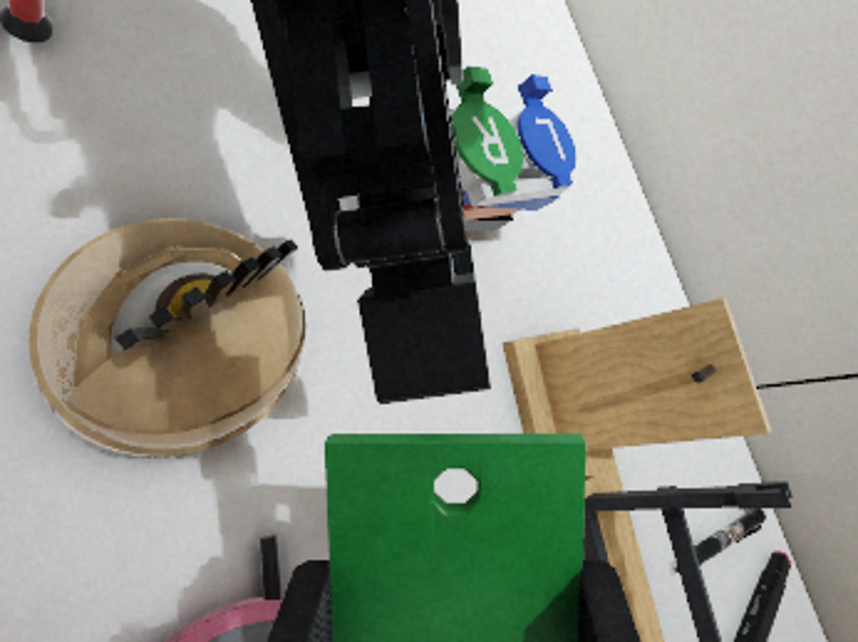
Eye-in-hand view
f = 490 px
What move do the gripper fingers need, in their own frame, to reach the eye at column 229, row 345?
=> left by 2.8 in, up by 1.3 in, forward by 2.4 in
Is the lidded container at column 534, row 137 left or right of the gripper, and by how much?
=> right by 1.5 in
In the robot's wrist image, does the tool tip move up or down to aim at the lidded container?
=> up
